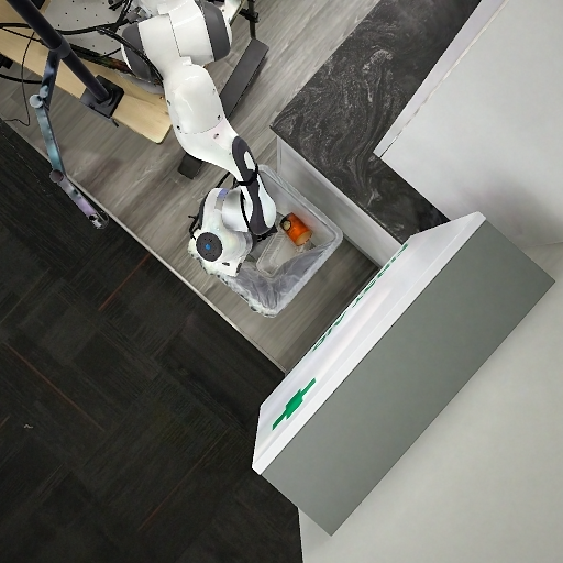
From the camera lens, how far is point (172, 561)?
8.209 ft

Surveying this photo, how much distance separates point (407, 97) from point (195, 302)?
51.34 inches

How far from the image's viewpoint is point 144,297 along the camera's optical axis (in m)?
2.51

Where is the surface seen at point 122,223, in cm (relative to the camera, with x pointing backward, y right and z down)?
(-250.7, -70.6, -25.7)

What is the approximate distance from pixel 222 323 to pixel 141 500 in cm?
86.4

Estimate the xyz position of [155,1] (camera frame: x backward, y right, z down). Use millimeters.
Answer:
(-1079, -241, -536)

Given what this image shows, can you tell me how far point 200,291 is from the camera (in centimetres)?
251.0

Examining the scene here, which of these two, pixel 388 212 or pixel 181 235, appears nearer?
pixel 388 212

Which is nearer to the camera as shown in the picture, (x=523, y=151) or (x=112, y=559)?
(x=523, y=151)

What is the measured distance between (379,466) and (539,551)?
35.9 cm

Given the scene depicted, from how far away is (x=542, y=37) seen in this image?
21.28 inches

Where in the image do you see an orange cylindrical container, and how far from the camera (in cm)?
(295,230), 206.5 cm

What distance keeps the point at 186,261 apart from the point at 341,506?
184.1cm

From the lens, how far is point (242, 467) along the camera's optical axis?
98.67 inches

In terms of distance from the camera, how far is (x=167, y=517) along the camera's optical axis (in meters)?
2.50

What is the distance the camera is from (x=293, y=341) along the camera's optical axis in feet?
8.24

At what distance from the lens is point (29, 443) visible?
250.1cm

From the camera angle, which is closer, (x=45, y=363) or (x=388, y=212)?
(x=388, y=212)
